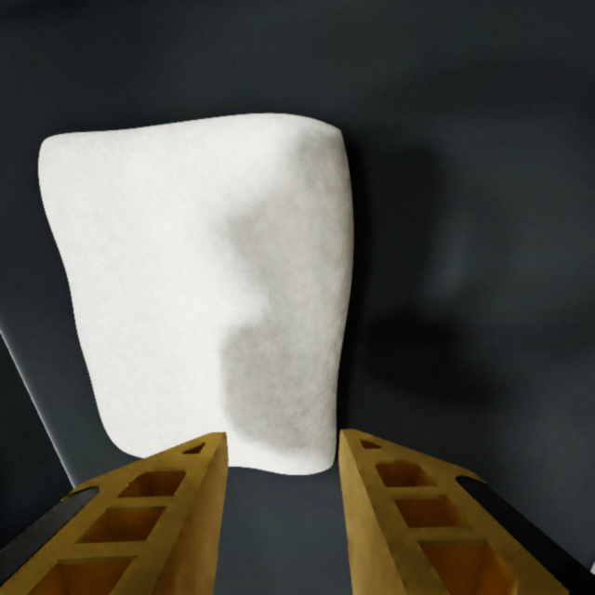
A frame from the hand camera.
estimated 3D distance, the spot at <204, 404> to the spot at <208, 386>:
1.1 cm
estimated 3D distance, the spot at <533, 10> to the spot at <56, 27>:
17.0 cm
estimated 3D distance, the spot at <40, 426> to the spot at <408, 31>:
29.7 cm
